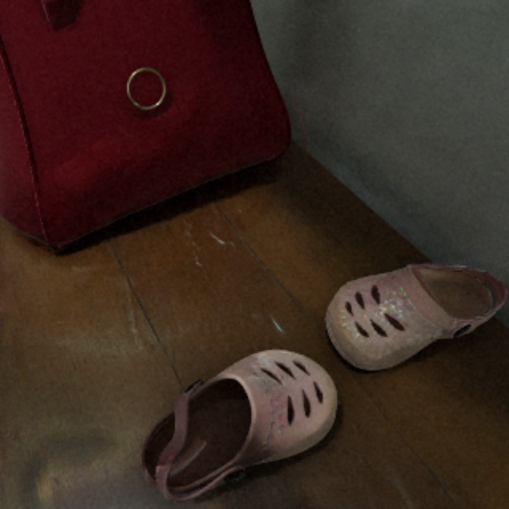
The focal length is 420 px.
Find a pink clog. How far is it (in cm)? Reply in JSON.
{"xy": [420, 295], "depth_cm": 34.2}
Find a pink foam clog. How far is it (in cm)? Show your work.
Position in the image: (177, 465)
Edge pixels: (141, 462), (332, 379)
Apparent size = √((332 − 141)² + (462 − 379)²) = 208 px
Physical size ≈ 15.3 cm
Distance from the camera = focal length × physical size ÷ apparent size = 420 × 15.3 ÷ 208 = 30.9 cm
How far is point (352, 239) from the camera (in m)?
0.466
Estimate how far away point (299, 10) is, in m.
0.528
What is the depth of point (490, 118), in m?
0.363
